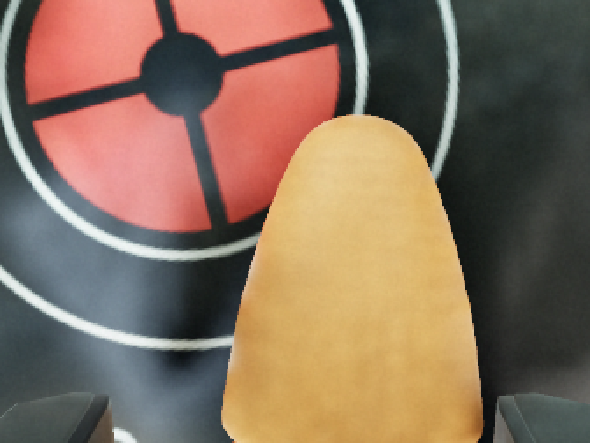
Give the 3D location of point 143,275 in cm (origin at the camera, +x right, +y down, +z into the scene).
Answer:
(-2.5, 0.9, 13.3)

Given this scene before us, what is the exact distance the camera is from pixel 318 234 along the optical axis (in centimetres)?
10.1

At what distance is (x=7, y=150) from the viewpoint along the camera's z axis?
0.13m

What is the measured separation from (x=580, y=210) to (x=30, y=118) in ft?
0.30

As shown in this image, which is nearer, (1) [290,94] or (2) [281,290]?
(2) [281,290]

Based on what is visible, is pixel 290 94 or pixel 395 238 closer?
pixel 395 238

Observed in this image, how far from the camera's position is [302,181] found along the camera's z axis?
0.11 metres

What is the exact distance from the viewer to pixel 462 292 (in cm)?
10.7

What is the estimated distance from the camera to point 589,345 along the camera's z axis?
0.424 feet

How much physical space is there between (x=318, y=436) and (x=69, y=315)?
2.23 inches

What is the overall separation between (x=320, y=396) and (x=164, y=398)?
1.80 inches

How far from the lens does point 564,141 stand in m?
0.13

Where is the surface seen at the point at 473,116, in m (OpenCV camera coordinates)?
(0.029, -0.017, 0.129)

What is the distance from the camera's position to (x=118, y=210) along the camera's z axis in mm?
133

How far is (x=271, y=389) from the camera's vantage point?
100 millimetres

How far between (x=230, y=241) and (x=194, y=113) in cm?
2.2

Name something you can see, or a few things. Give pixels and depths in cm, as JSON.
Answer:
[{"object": "carrot", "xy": [369, 227], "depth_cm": 10.0}]

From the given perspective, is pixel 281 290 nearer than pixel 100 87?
Yes
